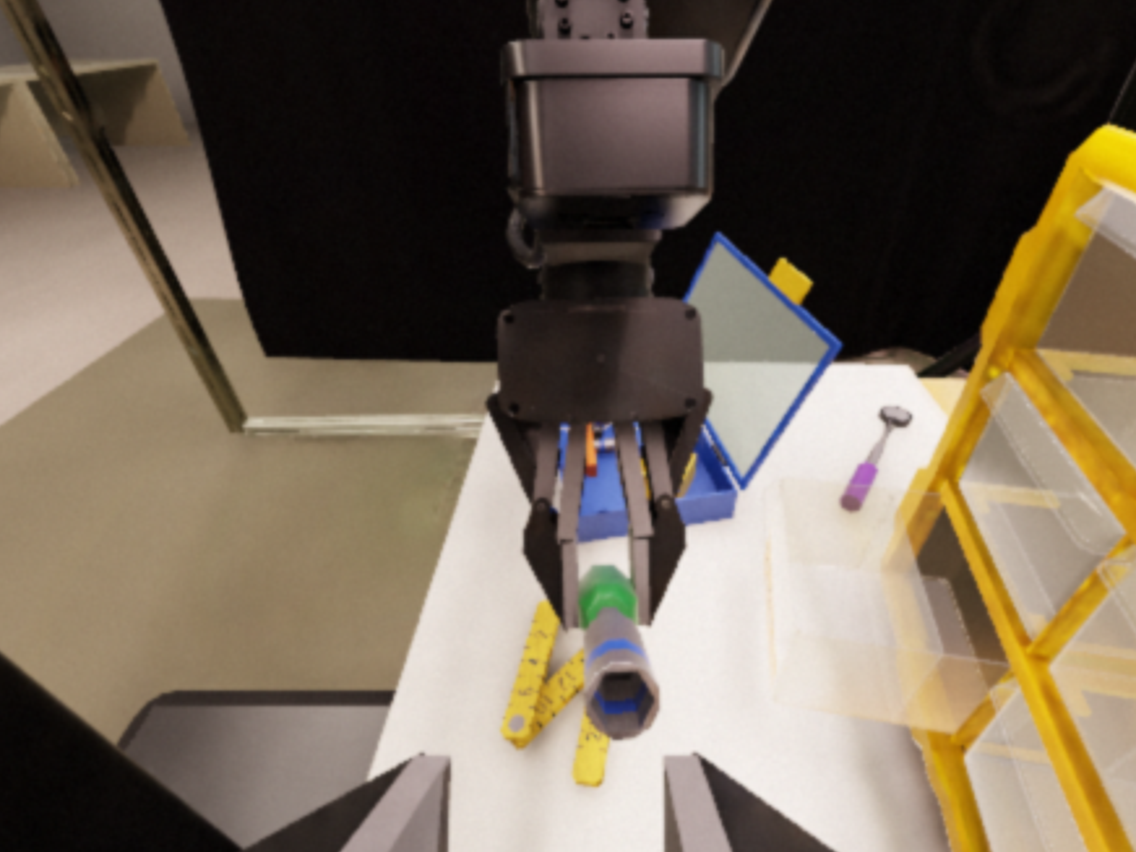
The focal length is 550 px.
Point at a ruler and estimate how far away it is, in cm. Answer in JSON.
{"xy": [525, 717], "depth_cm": 33.8}
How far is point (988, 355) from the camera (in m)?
0.301
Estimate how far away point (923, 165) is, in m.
1.525
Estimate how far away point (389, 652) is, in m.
1.046
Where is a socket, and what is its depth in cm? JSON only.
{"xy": [629, 691], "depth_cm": 16.2}
